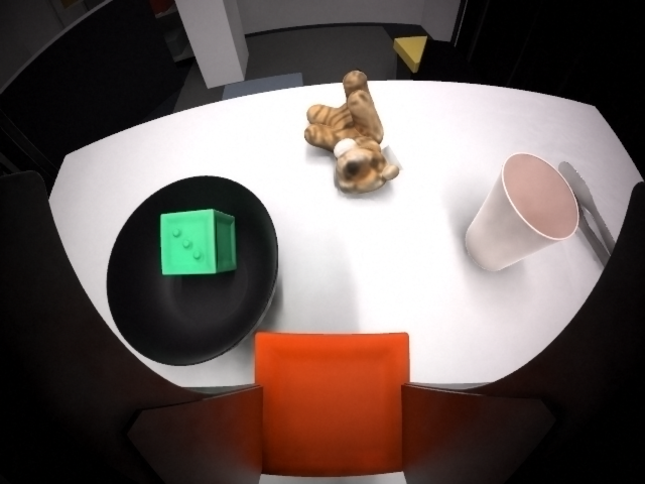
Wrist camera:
Tell me how far it is between the brown striped plush toy at column 353, row 135 and the pinkish cup at column 508, row 217.
=> Approximately 182 millimetres.
Depth reading at the green block at column 184, row 250?
=> Approximately 222 millimetres.
Looking at this photo, what's the depth of the orange-red block at column 344, row 401?
=> Approximately 85 millimetres.
The pinkish cup at column 508, row 217 — depth?
=> Approximately 187 millimetres.
